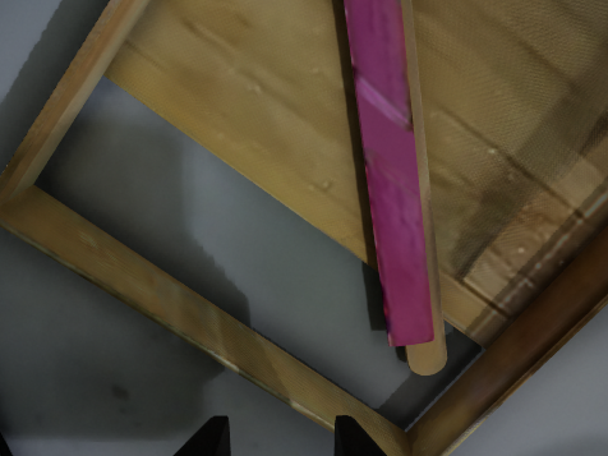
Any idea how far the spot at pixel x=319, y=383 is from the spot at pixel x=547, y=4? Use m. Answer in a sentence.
Taking depth into account, the spot at pixel x=319, y=383 and the spot at pixel x=547, y=4 are 0.093 m apart.
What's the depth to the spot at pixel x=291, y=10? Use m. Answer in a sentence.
The distance from the camera to the spot at pixel x=291, y=10 comes out to 0.121 m.
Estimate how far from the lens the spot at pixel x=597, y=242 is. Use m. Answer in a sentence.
In camera coordinates, the spot at pixel x=597, y=242 has a depth of 0.136 m.
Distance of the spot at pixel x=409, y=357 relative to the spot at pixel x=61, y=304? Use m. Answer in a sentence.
The direct distance between the spot at pixel x=61, y=304 and the spot at pixel x=409, y=357 works out to 0.082 m.
